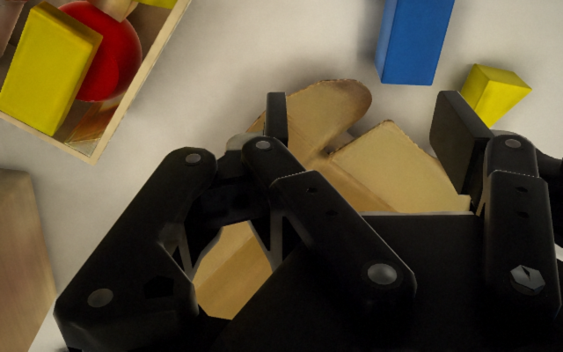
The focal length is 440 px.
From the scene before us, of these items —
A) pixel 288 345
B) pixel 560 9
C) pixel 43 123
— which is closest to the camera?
pixel 288 345

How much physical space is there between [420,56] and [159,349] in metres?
0.211

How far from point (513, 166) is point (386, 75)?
5.65 inches

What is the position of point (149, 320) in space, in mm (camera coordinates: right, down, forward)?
(-23, 25, 75)

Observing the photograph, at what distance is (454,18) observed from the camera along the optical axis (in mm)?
257

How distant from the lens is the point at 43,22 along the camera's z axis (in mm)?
197

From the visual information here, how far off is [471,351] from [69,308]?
0.067 metres

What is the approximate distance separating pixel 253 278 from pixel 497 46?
214 mm

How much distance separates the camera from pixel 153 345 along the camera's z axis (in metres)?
0.079

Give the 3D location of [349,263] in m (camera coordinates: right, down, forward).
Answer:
(0.012, 0.016, 0.079)

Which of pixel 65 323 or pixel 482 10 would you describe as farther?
pixel 482 10

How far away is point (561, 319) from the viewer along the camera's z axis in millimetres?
76

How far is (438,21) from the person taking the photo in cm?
22.9

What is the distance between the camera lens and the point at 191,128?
300 mm

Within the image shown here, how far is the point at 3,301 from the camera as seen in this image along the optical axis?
307 millimetres

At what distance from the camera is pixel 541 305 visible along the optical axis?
2.85 inches

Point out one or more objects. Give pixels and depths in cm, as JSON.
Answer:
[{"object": "blue block", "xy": [422, 32], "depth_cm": 23.2}, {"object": "flat yellow block", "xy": [38, 81], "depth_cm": 21.3}]
